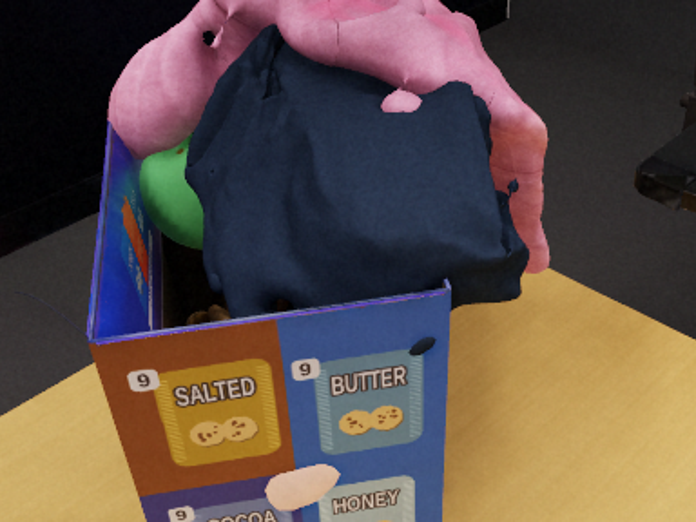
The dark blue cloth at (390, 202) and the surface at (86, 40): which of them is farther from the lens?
surface at (86, 40)
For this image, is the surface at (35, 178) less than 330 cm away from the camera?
Yes.
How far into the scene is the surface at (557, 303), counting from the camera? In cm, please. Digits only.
71.1
